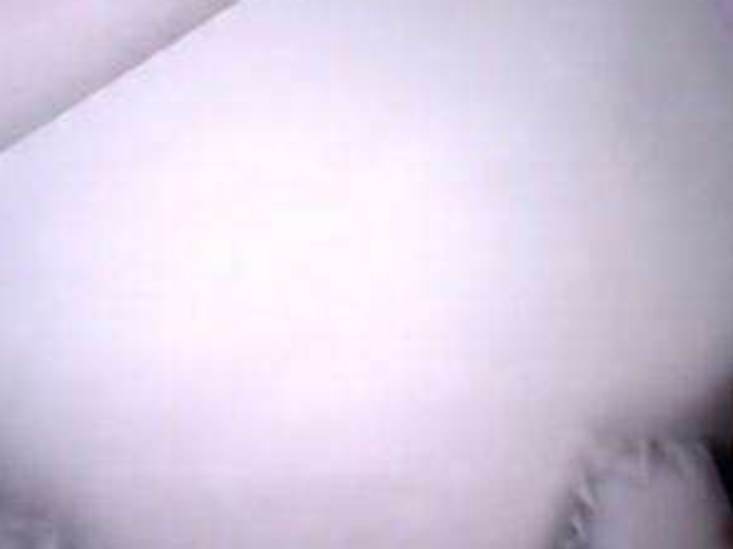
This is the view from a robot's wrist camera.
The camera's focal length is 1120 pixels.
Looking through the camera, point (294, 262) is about 60 millimetres away.
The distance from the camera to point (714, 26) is 63 millimetres.
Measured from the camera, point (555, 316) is 61 millimetres away.
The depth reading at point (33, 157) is 61 millimetres.
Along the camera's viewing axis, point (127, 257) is 60 millimetres out.
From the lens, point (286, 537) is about 63 millimetres away.
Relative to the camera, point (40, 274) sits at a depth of 60 millimetres.
